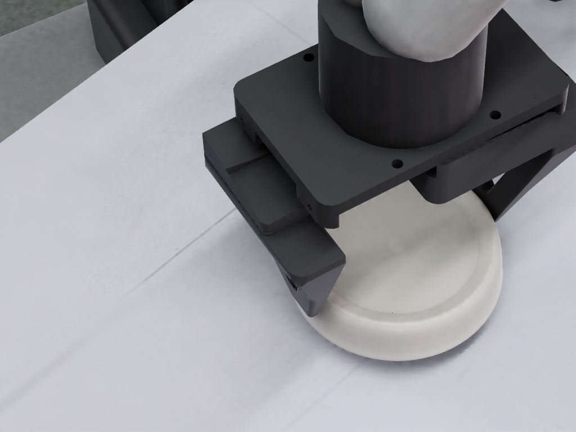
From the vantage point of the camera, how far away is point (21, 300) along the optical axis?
747 millimetres

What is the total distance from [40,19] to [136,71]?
0.950m

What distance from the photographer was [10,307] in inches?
29.33

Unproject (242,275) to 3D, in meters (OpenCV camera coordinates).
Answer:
(-0.019, 0.024, 0.749)

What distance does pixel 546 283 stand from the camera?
2.429 ft

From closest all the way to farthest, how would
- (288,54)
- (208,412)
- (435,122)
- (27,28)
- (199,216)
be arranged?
1. (435,122)
2. (208,412)
3. (199,216)
4. (288,54)
5. (27,28)

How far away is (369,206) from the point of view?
28.61 inches

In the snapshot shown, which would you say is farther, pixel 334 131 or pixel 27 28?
pixel 27 28

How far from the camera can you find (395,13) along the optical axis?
0.578 m

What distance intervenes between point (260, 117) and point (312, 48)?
3.6cm

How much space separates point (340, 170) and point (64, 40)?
883 millimetres

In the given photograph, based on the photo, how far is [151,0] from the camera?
134.6cm

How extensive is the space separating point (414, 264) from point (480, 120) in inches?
3.75

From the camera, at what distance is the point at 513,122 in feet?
2.082

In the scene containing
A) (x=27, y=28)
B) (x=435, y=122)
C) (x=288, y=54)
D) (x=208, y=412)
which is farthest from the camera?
(x=27, y=28)

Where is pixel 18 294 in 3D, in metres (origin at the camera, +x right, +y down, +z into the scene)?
(-0.109, 0.032, 0.749)

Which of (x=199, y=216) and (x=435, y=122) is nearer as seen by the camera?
(x=435, y=122)

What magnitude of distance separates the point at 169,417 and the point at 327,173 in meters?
0.142

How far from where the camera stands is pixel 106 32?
1.396 metres

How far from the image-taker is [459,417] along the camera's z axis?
705 millimetres

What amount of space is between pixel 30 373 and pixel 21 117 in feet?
2.365

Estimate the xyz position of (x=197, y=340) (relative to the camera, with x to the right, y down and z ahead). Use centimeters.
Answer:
(-3.6, 4.9, 73.1)

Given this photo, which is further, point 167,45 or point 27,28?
point 27,28
